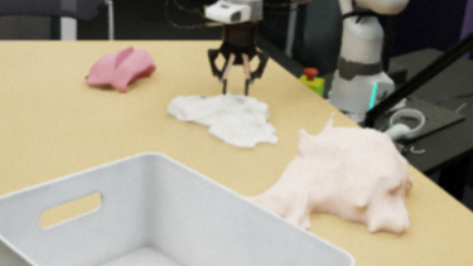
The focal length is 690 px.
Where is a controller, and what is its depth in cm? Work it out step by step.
Position in the image: (395, 135)
Edges: (388, 128), (425, 118)
Span in pixels = sqrt((425 - 388)^2 + (128 - 118)^2) = 38 px
Physical span ≈ 10.2 cm
Distance = focal length * physical span / span in pixels = 690 * 10.2 / 38 = 185.2 cm
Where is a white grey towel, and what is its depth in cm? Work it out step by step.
Position in the image: (231, 115)
Edges: (177, 97), (276, 134)
Span in pixels = sqrt((276 - 177)^2 + (134 - 97)^2) = 106 px
Physical span ≈ 24.8 cm
Distance = focal length * physical span / span in pixels = 690 * 24.8 / 106 = 161.4 cm
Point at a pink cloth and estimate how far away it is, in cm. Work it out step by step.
Position in the image: (124, 69)
Edges: (108, 54), (129, 85)
Span in pixels = sqrt((129 - 108)^2 + (85 - 54)^2) = 37 px
Physical span ≈ 9.7 cm
Distance = focal length * physical span / span in pixels = 690 * 9.7 / 37 = 180.9 cm
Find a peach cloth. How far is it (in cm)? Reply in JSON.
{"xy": [358, 193], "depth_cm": 120.9}
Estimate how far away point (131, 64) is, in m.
1.703
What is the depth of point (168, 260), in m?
1.033
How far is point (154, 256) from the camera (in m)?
1.040
